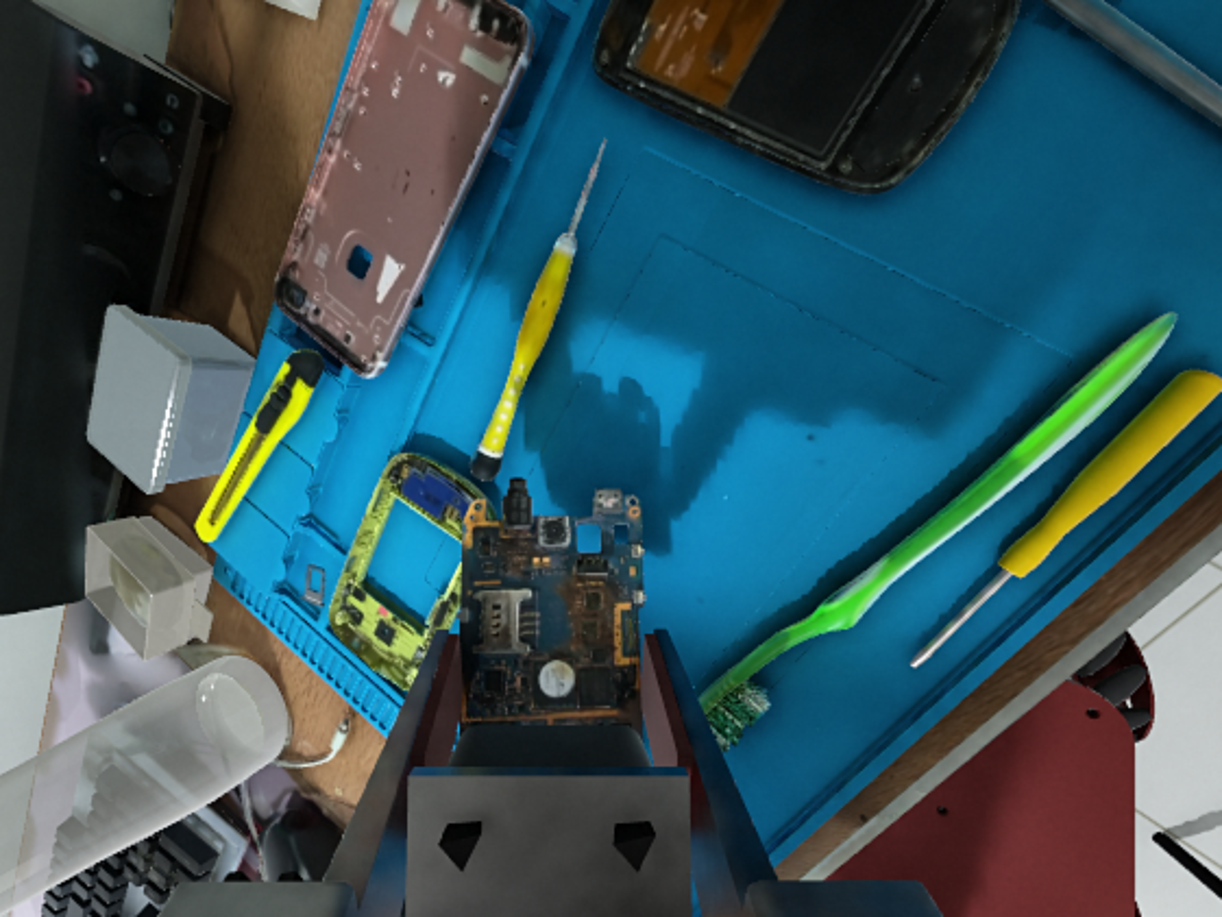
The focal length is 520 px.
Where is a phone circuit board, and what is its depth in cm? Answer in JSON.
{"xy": [523, 643], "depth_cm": 15.0}
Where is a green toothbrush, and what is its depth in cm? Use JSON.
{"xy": [1072, 417], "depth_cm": 13.3}
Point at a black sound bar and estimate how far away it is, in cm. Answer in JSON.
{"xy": [55, 238], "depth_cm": 21.4}
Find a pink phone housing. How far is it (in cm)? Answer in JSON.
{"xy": [399, 197], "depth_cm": 19.9}
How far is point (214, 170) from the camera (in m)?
0.250
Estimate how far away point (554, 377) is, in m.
0.199
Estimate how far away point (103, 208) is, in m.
0.219
